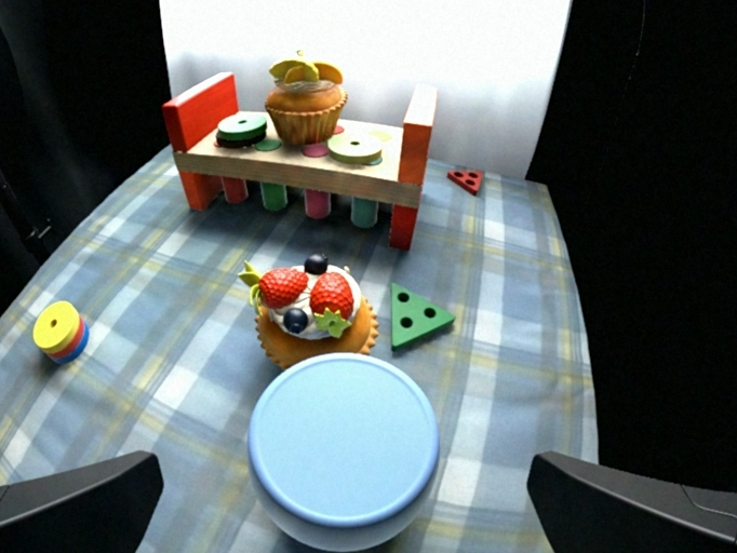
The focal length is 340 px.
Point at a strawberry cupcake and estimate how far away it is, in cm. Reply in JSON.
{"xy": [300, 328], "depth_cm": 16.0}
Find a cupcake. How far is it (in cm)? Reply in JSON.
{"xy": [311, 120], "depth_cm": 24.5}
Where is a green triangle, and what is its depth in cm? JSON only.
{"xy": [401, 312], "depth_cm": 22.8}
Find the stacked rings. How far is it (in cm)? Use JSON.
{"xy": [55, 328], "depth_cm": 18.4}
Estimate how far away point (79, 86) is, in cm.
46.3
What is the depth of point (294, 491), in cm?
7.0
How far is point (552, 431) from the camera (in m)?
0.17
